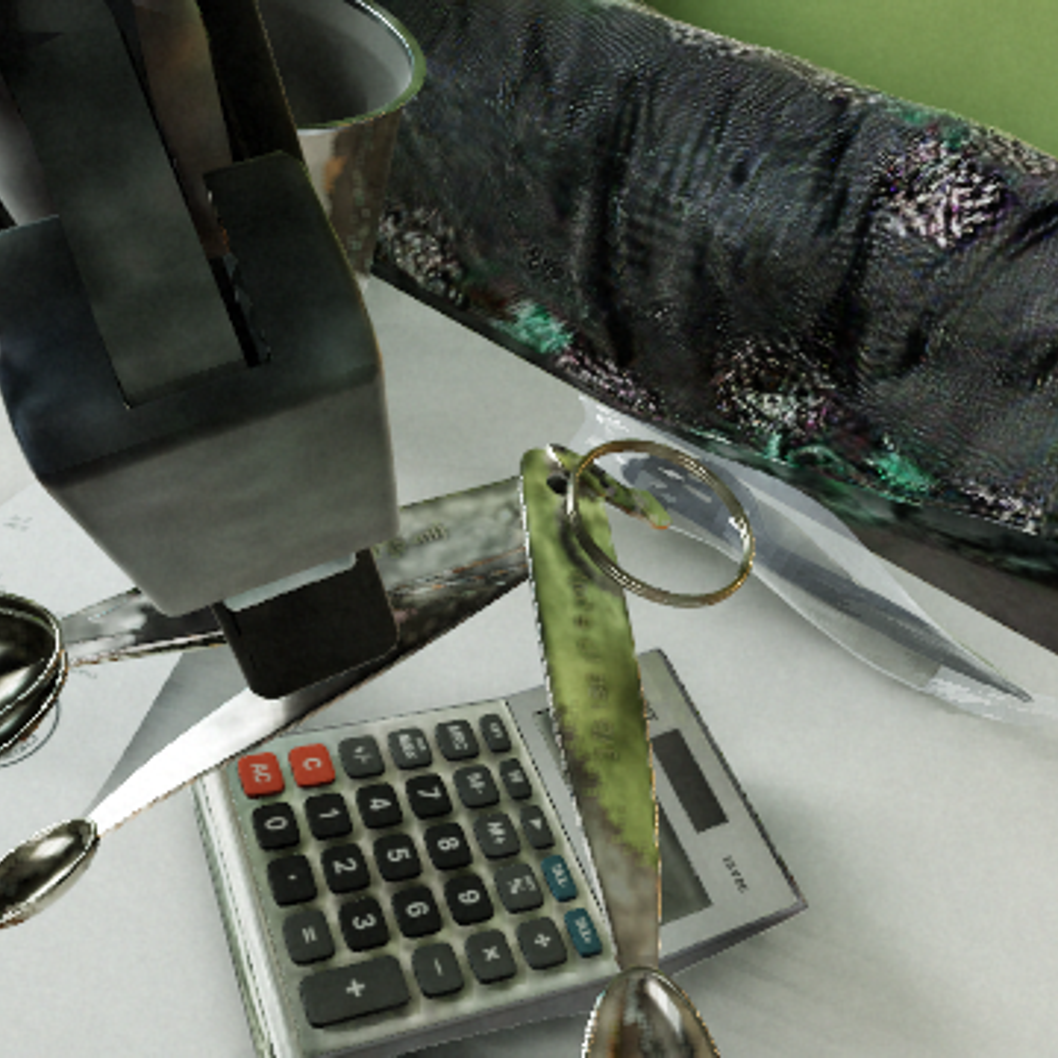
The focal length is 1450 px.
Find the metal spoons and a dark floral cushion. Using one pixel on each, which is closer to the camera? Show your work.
Metal spoons: at (562, 515), depth ≈ 21.2 cm
Dark floral cushion: at (906, 245), depth ≈ 94.6 cm
Compare the depths: 21.2 < 94.6
Closer: metal spoons
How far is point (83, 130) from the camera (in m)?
0.112
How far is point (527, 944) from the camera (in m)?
0.376
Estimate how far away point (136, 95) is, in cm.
11.4
